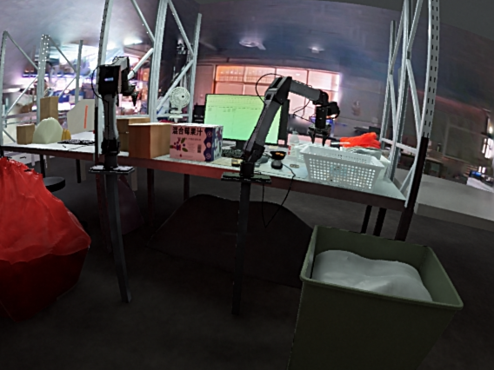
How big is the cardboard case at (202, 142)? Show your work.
Actual size ≈ 29.2 cm
Edge pixels: (170, 140), (221, 144)
Apparent size = √((221 − 170)² + (144 − 140)²) = 51 px
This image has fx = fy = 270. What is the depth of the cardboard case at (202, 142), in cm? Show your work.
Distance from the camera = focal length × actual size ÷ apparent size = 270 × 29.2 ÷ 51 = 154.6 cm
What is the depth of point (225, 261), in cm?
179.0
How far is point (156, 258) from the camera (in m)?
1.850
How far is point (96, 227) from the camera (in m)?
2.185
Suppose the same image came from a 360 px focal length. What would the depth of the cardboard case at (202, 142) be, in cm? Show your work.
Distance from the camera = focal length × actual size ÷ apparent size = 360 × 29.2 ÷ 51 = 206.1 cm
